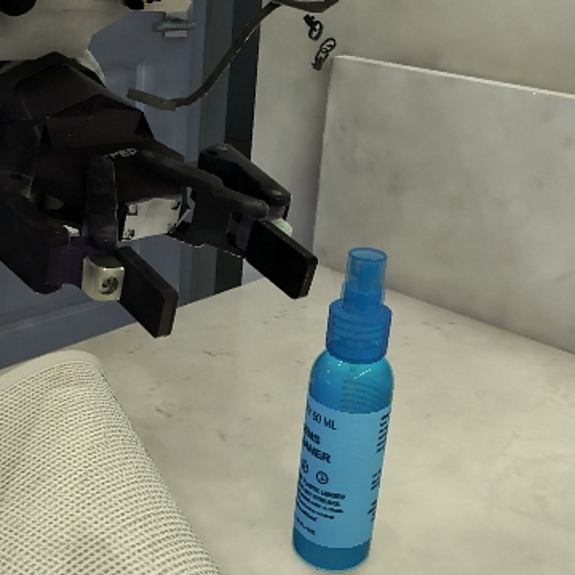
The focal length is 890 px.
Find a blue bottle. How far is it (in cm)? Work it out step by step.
Position in the image: (337, 411)
Endpoints: (300, 456), (381, 467)
Size in pixels = √((381 − 300)² + (467 − 456)²) = 82 px
Physical size ≈ 3.0 cm
Distance from the camera = focal length × physical size ÷ size in pixels = 890 × 3.0 ÷ 82 = 32.6 cm
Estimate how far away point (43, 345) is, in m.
2.139
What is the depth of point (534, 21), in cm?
53.3
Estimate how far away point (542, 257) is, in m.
0.546
